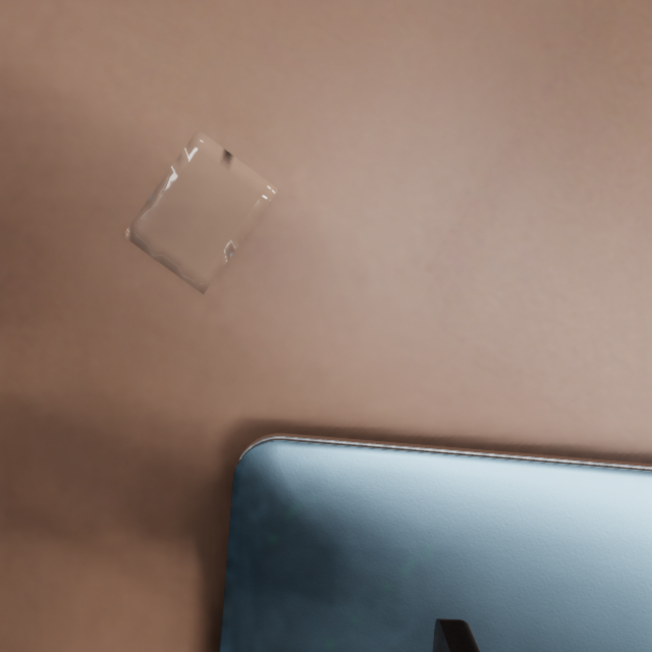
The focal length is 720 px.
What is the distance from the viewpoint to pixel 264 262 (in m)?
0.19

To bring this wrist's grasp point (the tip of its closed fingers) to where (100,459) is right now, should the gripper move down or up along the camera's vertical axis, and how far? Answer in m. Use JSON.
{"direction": "up", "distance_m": 0.028}

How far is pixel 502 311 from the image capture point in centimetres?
19.2

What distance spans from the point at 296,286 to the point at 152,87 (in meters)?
0.06

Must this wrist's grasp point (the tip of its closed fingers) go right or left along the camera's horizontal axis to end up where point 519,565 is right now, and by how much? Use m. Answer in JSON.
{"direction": "right", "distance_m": 0.071}

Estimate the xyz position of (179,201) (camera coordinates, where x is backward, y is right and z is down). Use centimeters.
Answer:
(-18.8, -3.8, -3.3)

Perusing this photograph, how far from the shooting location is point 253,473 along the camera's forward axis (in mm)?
179

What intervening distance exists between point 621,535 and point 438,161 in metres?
0.11

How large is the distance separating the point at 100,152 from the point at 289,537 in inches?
4.33

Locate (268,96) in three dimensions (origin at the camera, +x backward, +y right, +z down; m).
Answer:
(-0.186, -0.015, -0.059)

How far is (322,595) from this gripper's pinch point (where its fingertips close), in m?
0.03

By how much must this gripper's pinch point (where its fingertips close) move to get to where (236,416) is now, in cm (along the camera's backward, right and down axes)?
(-3.7, -0.2, -4.0)

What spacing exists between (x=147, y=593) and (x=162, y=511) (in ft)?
0.08

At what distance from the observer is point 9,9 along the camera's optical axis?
0.18m

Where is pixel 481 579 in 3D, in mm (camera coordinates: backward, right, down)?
(-181, 39, 64)

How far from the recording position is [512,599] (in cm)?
18.2

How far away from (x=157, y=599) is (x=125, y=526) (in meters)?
0.02

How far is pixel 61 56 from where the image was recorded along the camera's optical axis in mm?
184

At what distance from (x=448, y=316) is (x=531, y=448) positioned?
0.141 ft

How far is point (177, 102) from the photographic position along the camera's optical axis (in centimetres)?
18.6

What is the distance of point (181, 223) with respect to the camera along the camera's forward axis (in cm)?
18.8

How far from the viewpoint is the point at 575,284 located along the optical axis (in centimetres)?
19.2
